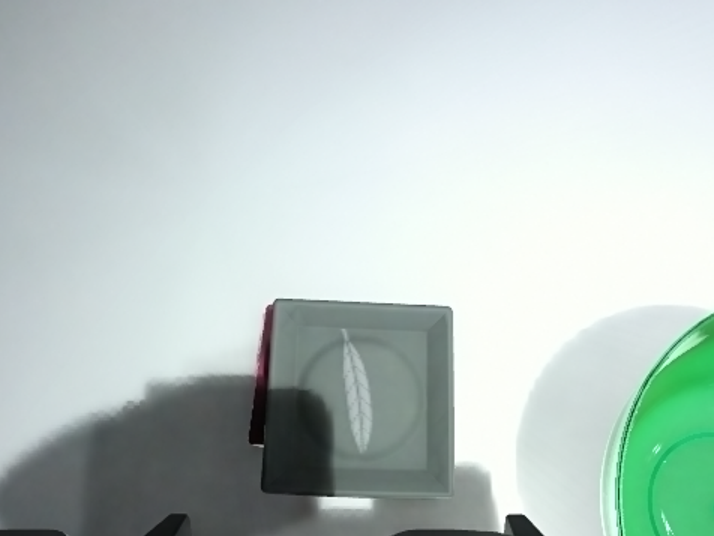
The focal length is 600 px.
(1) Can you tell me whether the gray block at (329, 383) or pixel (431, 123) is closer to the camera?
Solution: I'd say the gray block at (329, 383).
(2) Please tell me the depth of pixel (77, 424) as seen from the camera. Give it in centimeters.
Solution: It's about 28.2 cm away.
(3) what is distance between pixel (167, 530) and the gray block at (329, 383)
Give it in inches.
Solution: I'd say 2.4 in.
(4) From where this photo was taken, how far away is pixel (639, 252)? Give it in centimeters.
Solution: About 29.6 cm from the camera.
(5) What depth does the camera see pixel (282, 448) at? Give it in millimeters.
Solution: The depth is 171 mm.
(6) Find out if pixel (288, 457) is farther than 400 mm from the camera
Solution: No
